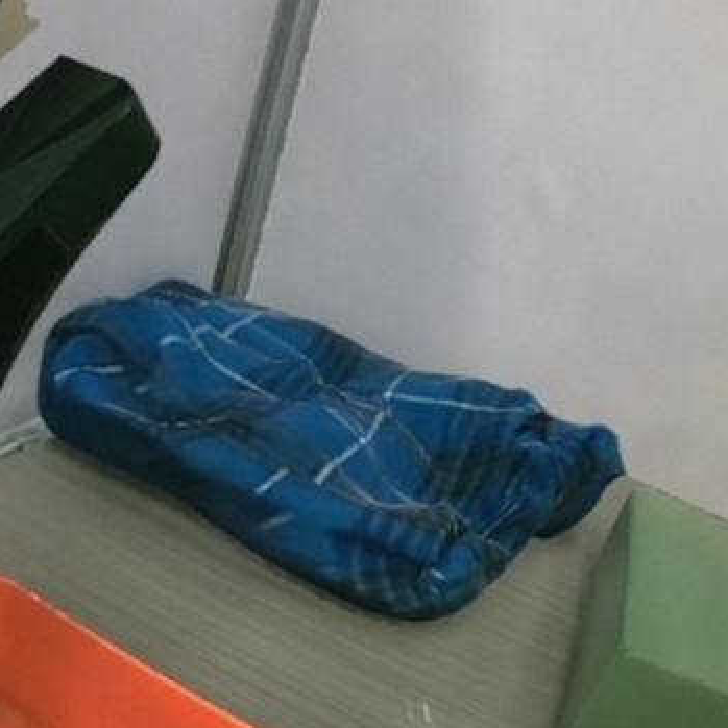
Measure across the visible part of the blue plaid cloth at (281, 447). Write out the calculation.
Actual size ~ 32.0 cm
Edges: (40, 369), (555, 536)
Size in the image = sqrt((555 - 40)**2 + (536 - 369)**2) = 541 px
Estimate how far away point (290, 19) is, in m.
0.59
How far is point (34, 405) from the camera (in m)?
0.54
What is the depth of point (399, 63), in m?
0.59
